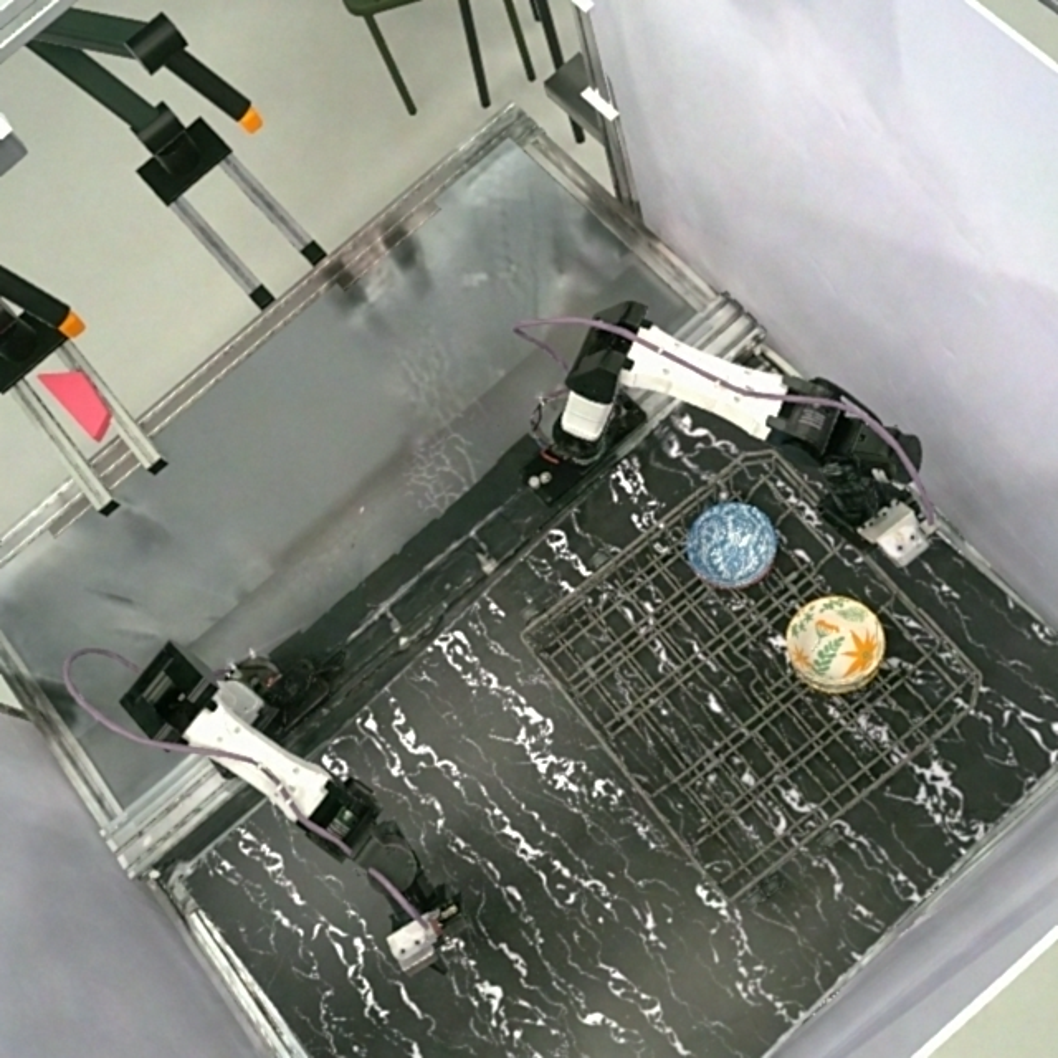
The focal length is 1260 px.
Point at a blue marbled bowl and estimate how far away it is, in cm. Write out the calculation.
Location: (733, 548)
Edge pixels: (687, 544), (775, 544)
Size in the image = 775 - 687 = 88 px
Real size ≈ 11.8 cm
Distance from the camera = focal length * real size / size in the image = 1260 * 11.8 / 88 = 169.0 cm
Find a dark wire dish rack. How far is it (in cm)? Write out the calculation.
Location: (607, 564)
Edge pixels: (650, 527), (861, 798)
Size in the image = sqrt((861 - 650)^2 + (798 - 527)^2) = 343 px
Real size ≈ 45.5 cm
Distance from the camera = focal length * real size / size in the image = 1260 * 45.5 / 343 = 167.1 cm
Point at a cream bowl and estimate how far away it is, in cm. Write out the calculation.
Location: (838, 635)
Edge pixels: (786, 641), (884, 641)
Size in the image = 884 - 786 = 98 px
Real size ≈ 12.3 cm
Distance from the camera = focal length * real size / size in the image = 1260 * 12.3 / 98 = 158.1 cm
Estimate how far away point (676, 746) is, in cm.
169.8
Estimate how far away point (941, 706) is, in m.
1.65
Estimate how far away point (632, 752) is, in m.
1.73
